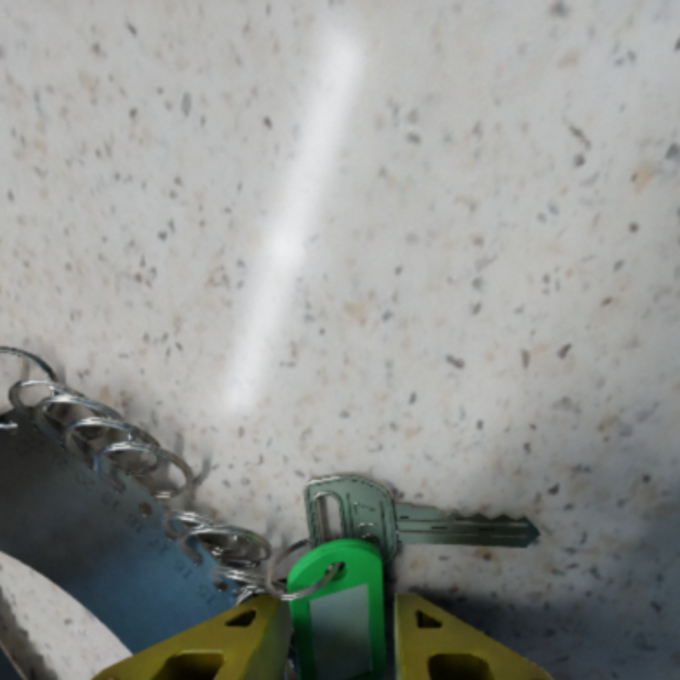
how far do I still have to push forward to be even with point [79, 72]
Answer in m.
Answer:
0.026 m
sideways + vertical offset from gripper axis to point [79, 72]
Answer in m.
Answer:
Left: 0.060 m, then up: 0.127 m
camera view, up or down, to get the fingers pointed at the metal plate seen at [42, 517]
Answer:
Up
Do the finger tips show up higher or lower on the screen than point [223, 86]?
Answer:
Lower
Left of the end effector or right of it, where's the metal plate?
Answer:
Left
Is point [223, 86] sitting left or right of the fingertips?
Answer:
Left
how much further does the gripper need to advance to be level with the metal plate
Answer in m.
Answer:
0.016 m
